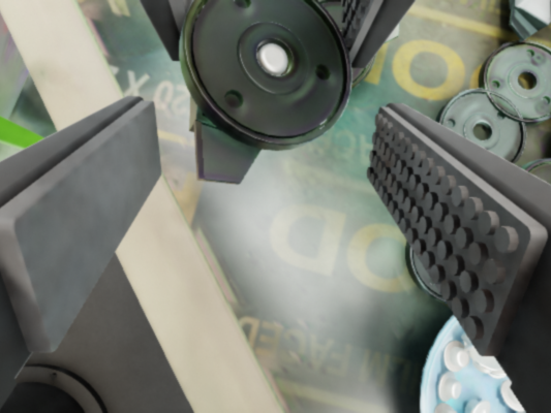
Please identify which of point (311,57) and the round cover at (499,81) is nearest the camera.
Point (311,57).
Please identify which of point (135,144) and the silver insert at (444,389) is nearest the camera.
Point (135,144).
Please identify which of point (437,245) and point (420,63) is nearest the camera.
Point (437,245).
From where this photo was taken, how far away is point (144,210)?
Roughly 6.9 inches.
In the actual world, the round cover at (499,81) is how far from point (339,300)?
roughly 5.3 inches
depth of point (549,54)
7.7 inches, roughly.
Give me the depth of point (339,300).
It's roughly 7.1 inches from the lens.
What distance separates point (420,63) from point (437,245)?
Straight line: 6.4 inches.
